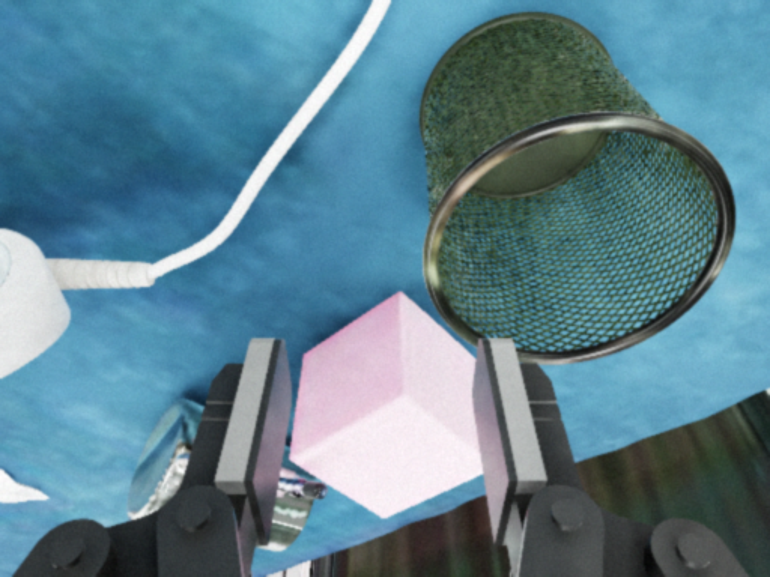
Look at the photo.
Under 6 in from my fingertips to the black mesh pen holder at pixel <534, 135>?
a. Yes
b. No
a. Yes
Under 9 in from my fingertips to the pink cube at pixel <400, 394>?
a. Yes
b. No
a. Yes
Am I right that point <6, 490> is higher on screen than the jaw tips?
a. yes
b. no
b. no
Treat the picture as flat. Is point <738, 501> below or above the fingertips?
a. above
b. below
b. below
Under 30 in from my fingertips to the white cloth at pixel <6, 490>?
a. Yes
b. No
a. Yes
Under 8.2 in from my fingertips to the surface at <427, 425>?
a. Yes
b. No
a. Yes
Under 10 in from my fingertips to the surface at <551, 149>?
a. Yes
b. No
a. Yes
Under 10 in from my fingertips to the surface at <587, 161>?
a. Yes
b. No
a. Yes
